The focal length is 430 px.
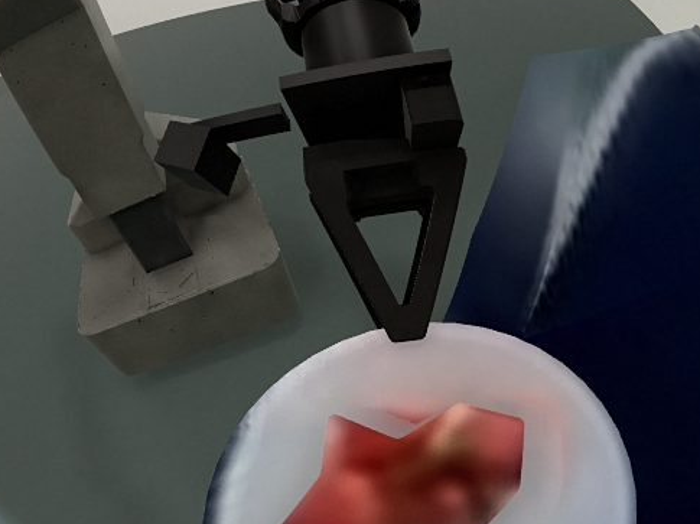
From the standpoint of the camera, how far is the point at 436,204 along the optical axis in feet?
0.552

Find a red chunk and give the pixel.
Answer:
(458, 478)

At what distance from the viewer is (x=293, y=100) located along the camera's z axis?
0.157 meters

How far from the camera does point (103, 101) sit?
60.4 centimetres

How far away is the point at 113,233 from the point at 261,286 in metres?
0.428

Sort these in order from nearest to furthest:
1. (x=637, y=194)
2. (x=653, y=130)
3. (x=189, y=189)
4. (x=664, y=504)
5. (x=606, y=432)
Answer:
1. (x=606, y=432)
2. (x=653, y=130)
3. (x=637, y=194)
4. (x=664, y=504)
5. (x=189, y=189)

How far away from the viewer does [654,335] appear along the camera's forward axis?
266 millimetres

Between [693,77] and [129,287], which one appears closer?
[693,77]

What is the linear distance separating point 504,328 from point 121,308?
0.787m

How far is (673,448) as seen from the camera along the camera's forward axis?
10.86 inches

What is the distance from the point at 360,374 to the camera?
17.6cm

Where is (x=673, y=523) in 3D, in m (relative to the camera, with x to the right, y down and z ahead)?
(0.317, 0.246, 0.276)

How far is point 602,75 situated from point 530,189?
0.103 meters

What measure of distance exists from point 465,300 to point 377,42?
27.2 centimetres

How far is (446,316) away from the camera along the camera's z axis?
411 mm

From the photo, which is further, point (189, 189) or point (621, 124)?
point (189, 189)

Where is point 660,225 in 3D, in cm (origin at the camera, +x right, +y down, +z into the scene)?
(20.7, -2.0, 23.4)

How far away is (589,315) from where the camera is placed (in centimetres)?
30.7
